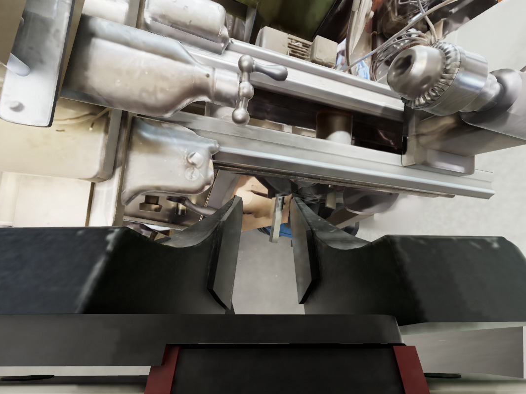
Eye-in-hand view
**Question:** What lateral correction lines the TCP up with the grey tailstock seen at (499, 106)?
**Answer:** Right: 22 cm.

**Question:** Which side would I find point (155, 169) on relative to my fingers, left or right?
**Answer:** Left.

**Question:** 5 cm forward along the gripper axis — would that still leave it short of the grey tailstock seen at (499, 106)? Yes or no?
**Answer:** Yes.

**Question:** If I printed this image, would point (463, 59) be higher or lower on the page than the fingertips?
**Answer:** Higher.

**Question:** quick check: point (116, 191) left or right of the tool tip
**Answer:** Left.

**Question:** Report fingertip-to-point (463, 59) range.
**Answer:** Approximately 19 cm.

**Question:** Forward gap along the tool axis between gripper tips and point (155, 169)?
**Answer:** Approximately 7 cm.

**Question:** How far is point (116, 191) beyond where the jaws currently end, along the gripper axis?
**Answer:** Approximately 4 cm.

